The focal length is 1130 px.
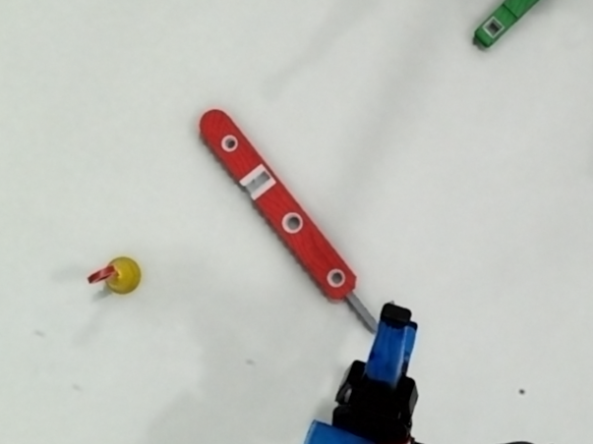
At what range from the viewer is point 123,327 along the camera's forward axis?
860 millimetres

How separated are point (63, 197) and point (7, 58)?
0.118 m

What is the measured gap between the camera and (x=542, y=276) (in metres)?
0.825

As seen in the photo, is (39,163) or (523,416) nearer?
(523,416)

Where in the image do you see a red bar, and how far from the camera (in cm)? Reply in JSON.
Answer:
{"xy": [301, 243], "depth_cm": 83.3}

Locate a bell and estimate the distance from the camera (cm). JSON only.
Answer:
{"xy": [117, 278], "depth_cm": 83.8}

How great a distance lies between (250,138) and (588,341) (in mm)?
292

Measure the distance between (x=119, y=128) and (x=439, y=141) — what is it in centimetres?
24.4

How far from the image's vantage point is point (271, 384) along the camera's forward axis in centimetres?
84.4

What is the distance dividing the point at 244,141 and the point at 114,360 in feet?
0.626

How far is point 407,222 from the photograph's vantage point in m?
0.839

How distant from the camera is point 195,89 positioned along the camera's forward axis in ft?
2.835

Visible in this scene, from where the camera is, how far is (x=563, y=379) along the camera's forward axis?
2.686ft

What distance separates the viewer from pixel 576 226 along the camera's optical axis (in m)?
0.824

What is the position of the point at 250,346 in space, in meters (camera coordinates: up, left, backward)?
(-0.093, 0.034, -0.848)

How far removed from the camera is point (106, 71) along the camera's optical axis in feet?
2.865

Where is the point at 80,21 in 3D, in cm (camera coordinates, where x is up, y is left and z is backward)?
(15.5, 16.7, -87.8)
